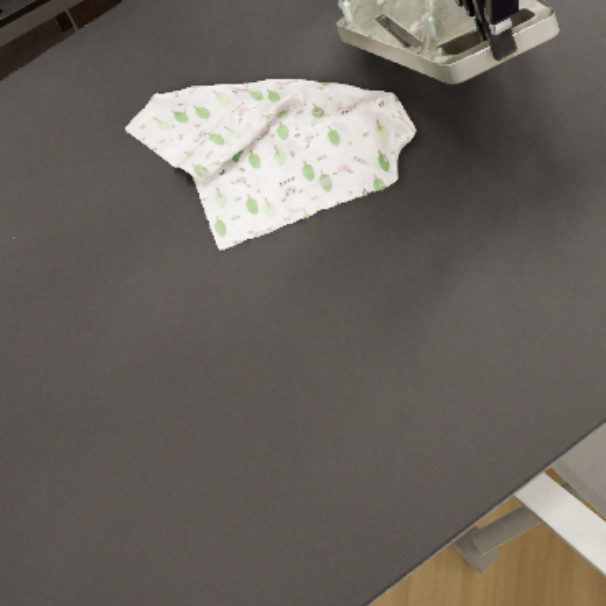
How wide is the white cloth at 353,145 from the gripper's point of view, in m?
Answer: 0.23
how far away is the white cloth at 353,145 from the camera in this shot
Give it in m.
Answer: 1.21
